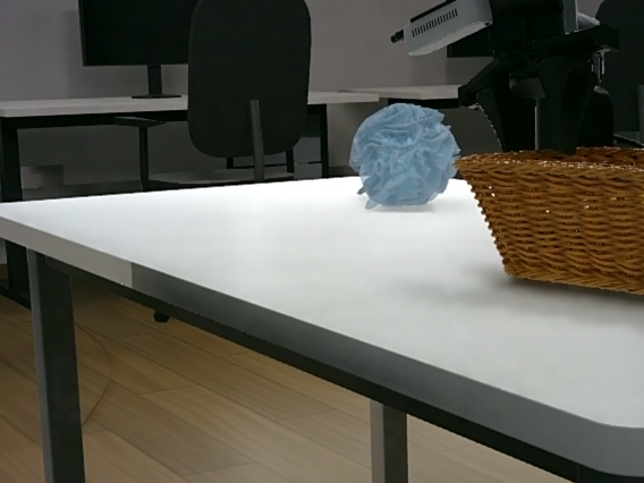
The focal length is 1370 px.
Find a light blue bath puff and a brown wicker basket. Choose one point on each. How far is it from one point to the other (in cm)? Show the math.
Light blue bath puff: pixel (418, 143), depth ≈ 153.0 cm
Brown wicker basket: pixel (533, 177), depth ≈ 99.7 cm
Gap in the image plane ≈ 13.2 cm
Depth gap = 153.0 - 99.7 = 53.3 cm
Distance = sqrt(gap in the image plane^2 + depth gap^2) = sqrt(13.2^2 + 53.3^2) = 54.9 cm
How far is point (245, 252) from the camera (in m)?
1.23
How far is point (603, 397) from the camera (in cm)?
71.4
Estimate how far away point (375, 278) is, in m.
1.09
